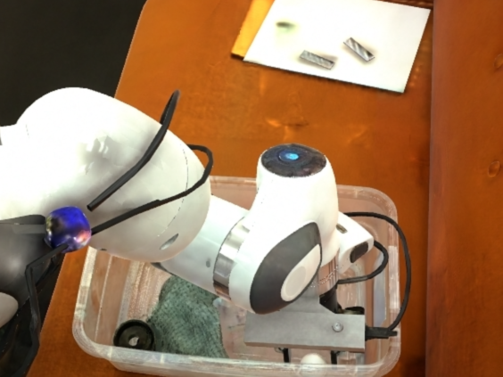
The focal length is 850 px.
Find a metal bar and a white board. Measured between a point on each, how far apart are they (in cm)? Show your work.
Metal bar: at (307, 53), depth ≈ 150.8 cm
White board: at (296, 29), depth ≈ 155.3 cm
Gap across the image ≈ 5.2 cm
Depth gap = 155.3 - 150.8 = 4.5 cm
Distance = √(gap across the image² + depth gap²) = √(5.2² + 4.5²) = 6.9 cm
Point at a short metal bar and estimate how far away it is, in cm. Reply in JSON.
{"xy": [353, 45], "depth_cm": 152.4}
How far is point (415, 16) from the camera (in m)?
1.583
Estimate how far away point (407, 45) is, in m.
1.531
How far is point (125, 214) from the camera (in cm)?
58.9
